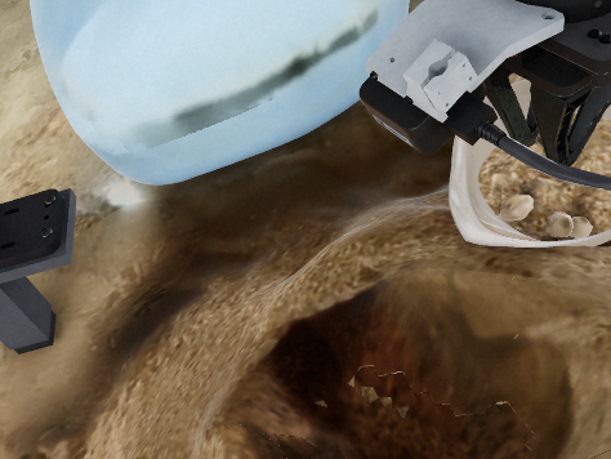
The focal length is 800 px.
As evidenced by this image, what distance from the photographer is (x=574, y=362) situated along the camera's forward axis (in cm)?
43.3

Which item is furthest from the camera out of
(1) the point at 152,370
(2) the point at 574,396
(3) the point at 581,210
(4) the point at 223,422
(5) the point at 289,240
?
(5) the point at 289,240

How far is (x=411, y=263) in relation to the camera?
535 millimetres

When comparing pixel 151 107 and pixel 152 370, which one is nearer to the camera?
pixel 152 370

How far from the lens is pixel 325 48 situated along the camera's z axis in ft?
2.497

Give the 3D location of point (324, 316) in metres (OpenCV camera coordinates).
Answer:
(0.013, 0.061, 0.565)

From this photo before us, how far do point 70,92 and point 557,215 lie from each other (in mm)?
465

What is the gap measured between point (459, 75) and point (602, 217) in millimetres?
252

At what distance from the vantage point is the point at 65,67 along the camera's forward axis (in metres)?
0.736

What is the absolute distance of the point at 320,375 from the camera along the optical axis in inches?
21.53

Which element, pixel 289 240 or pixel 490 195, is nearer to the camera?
pixel 490 195

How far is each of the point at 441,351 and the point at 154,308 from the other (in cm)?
35.3

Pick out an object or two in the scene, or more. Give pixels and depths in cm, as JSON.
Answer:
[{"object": "brown mound", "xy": [570, 325], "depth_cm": 44.3}]

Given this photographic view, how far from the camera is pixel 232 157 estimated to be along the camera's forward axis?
0.846 m

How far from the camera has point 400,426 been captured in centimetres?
52.2

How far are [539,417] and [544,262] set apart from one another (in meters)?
0.100

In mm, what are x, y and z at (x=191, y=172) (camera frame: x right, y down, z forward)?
(-121, -61, 848)

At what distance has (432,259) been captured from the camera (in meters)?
0.527
